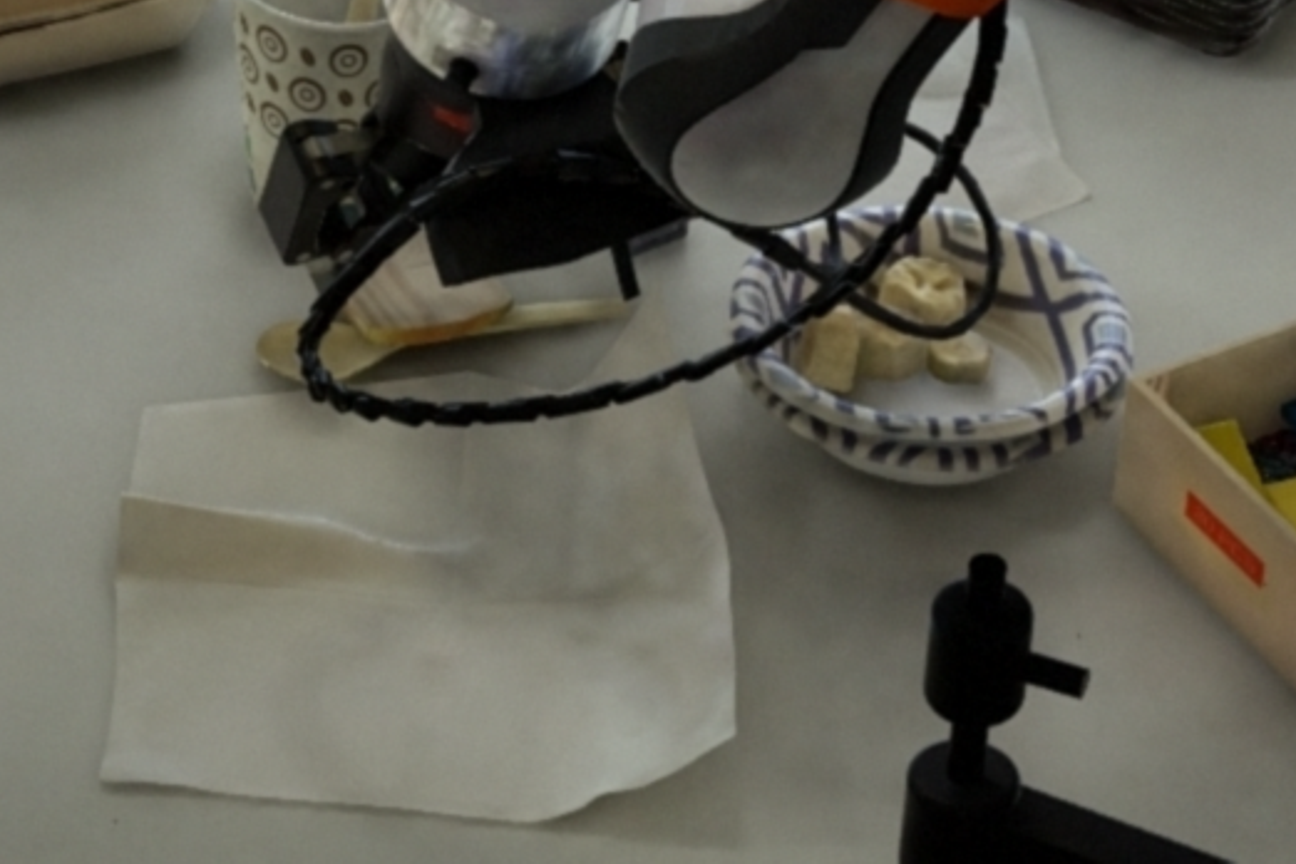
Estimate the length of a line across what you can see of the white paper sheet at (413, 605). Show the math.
Physical span ≈ 22.2 cm
Edge pixels: (117, 611), (729, 599)
Span in the image = sqrt((729 - 117)^2 + (611 - 599)^2) = 612 px
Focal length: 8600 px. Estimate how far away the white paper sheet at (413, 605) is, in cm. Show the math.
Distance from the camera = focal length * physical span / span in the image = 8600 * 22.2 / 612 = 312.0 cm
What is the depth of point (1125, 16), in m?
3.449
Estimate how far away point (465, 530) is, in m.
3.163
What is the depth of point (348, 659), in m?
3.099
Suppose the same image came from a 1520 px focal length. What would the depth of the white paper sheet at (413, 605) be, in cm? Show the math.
Distance from the camera = focal length * physical span / span in the image = 1520 * 22.2 / 612 = 55.1 cm
